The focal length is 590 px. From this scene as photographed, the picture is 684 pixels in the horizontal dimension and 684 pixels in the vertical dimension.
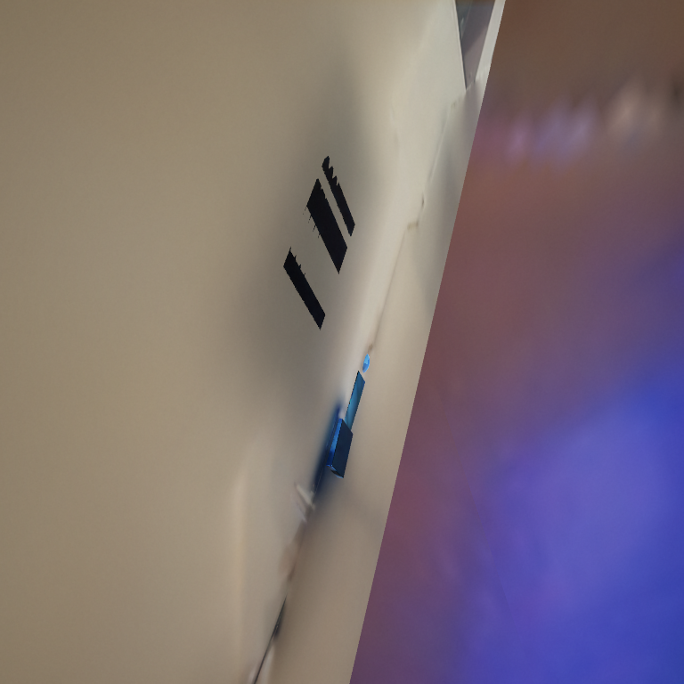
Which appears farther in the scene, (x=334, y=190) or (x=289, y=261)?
(x=334, y=190)

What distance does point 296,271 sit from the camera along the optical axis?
1.430 meters

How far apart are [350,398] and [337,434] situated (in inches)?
5.67

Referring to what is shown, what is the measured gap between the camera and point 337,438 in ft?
5.725

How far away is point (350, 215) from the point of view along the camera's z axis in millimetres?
1722

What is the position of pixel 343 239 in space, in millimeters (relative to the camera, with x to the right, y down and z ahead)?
(4, -296, 1688)

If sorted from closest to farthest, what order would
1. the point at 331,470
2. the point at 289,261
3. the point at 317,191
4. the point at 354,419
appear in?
the point at 289,261 < the point at 317,191 < the point at 331,470 < the point at 354,419

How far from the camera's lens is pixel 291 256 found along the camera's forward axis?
140.1cm

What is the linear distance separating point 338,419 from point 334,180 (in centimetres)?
69.9

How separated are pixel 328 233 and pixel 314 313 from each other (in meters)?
0.222

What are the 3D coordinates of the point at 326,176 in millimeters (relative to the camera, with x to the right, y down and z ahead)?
(-41, -435, 1545)

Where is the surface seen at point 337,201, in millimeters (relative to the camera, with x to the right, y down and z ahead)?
(-11, -389, 1629)

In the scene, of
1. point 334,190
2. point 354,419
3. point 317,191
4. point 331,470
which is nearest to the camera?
point 317,191

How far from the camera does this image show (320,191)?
151.7cm

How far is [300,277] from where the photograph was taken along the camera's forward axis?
145.5 centimetres

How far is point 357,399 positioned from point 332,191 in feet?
2.223

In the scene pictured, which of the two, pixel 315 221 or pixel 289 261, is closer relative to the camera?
pixel 289 261

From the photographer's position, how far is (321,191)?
5.011ft

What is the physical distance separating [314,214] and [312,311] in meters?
0.249

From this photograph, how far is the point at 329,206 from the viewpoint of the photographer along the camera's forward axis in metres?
1.582

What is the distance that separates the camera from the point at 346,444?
181.8 centimetres

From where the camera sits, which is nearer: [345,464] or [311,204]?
[311,204]

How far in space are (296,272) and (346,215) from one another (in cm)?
34.8
